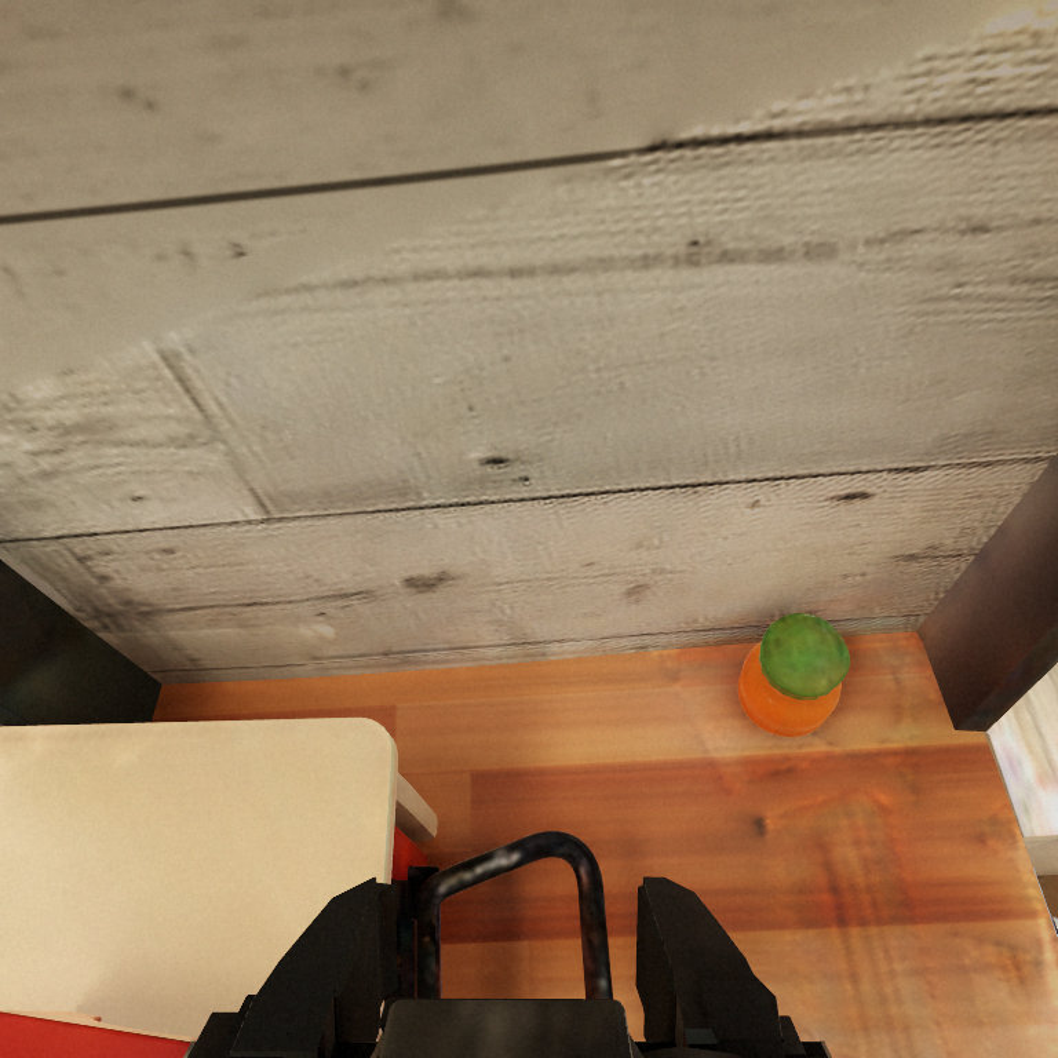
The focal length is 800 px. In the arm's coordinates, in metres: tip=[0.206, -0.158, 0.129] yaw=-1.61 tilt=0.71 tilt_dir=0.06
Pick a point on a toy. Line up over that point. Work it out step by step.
Toy: pixel (791, 671)
Going straight down, the gripper lands at: (551, 963)
Error right in the picture ≈ 0.089 m
Error up in the picture ≈ 0.089 m
Picture right, in the arm's axes = (cos(yaw), sin(yaw)) = (cos(-1.61), sin(-1.61)) = (-0.039, -0.999)
Picture up, in the arm's axes = (-sin(yaw), cos(yaw)) = (0.999, -0.039)
Move = error right · picture right + error up · picture up = 0.089 · (-0.039, -0.999) + 0.089 · (0.999, -0.039) = (0.085, -0.092) m
New position = tip + move = (0.206, -0.158) + (0.085, -0.092) = (0.291, -0.250) m
Length of the move = √(0.085² + (-0.092)²) = 0.125 m
Lined up already (within 0.02 m)? 0.125 ≥ 0.02, so no
